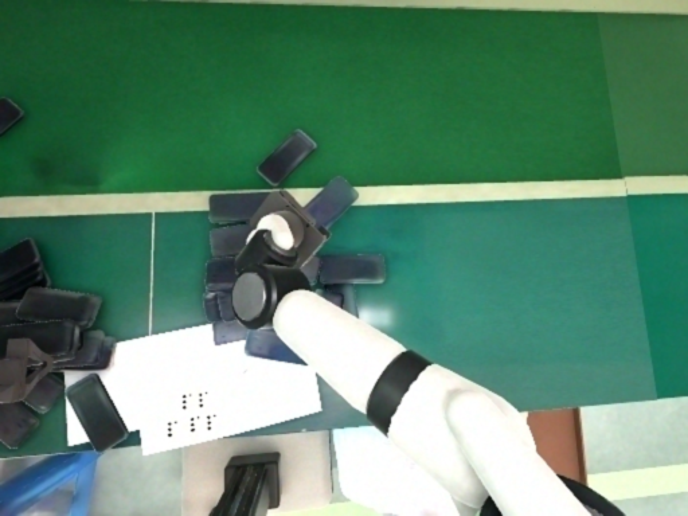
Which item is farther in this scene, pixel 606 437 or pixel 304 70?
pixel 606 437

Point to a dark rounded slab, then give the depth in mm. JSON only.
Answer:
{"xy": [90, 399], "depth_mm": 551}

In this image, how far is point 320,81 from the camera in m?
0.692

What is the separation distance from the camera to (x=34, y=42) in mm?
654

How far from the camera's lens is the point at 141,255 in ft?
1.978

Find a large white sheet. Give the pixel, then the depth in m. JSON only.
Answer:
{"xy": [180, 344], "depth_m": 0.582}

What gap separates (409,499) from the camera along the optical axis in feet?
2.249

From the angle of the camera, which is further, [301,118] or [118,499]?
[118,499]

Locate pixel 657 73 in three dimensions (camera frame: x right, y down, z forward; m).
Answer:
(0.706, -0.416, 0.768)

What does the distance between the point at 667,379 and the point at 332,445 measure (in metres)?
1.039

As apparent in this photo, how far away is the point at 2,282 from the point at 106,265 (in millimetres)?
148

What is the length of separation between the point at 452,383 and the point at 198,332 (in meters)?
0.484

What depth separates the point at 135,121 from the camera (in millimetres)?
645

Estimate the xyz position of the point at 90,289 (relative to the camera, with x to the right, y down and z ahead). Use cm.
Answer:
(-43.5, 5.4, 58.6)

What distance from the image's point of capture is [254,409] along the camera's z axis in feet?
1.884

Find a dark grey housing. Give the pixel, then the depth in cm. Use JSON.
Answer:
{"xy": [355, 270], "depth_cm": 62.0}

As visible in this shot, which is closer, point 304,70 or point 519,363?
point 519,363

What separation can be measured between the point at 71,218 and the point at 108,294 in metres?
0.154

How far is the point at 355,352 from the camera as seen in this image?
259 millimetres

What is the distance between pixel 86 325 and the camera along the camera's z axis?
555 millimetres
